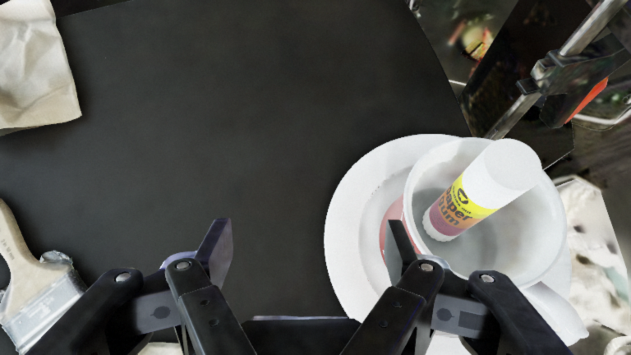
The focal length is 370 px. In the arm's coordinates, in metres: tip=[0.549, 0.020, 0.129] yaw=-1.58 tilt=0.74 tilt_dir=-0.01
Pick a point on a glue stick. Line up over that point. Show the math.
Glue stick: at (444, 211)
Going straight down, the gripper lands at: (310, 266)
Error right in the picture ≈ 0.092 m
Error up in the picture ≈ 0.028 m
Picture right, in the arm's axes = (cos(yaw), sin(yaw)) = (cos(-1.58), sin(-1.58)) = (-0.009, -1.000)
Picture up, in the arm's axes = (-sin(yaw), cos(yaw)) = (1.000, -0.009)
Move = error right * picture right + error up * picture up = 0.092 * (-0.009, -1.000) + 0.028 * (1.000, -0.009) = (0.027, -0.092) m
New position = tip + move = (0.549, 0.020) + (0.027, -0.092) = (0.576, -0.072) m
Length of the move = sqrt(0.027^2 + (-0.092)^2) = 0.096 m
Lined up before moving (within 0.02 m)? 0.096 >= 0.02, so no
